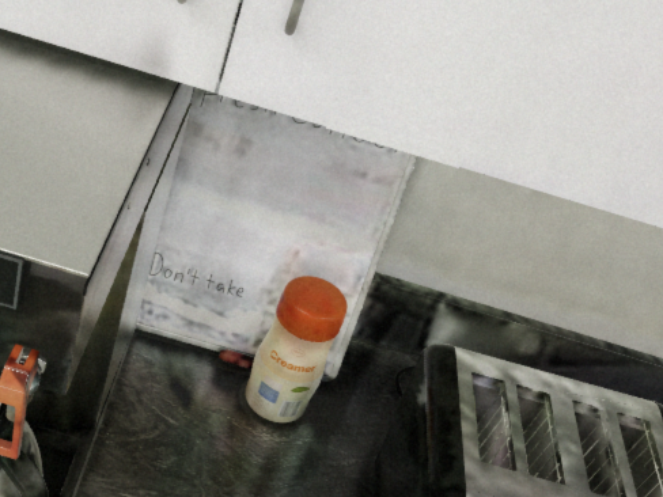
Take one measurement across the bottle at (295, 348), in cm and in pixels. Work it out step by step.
Actual span ≈ 7.3 cm
Edge pixels: (266, 336), (325, 362)
Span in pixels = sqrt((325 - 266)^2 + (362 - 336)^2) = 64 px
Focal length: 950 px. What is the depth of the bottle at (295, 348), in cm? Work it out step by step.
Distance = focal length * actual span / span in pixels = 950 * 7.3 / 64 = 108.4 cm
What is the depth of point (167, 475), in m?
1.024
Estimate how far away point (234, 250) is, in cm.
113.9
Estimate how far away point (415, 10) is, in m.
0.676
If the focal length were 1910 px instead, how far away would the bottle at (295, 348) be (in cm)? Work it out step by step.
Distance = focal length * actual span / span in pixels = 1910 * 7.3 / 64 = 217.9 cm
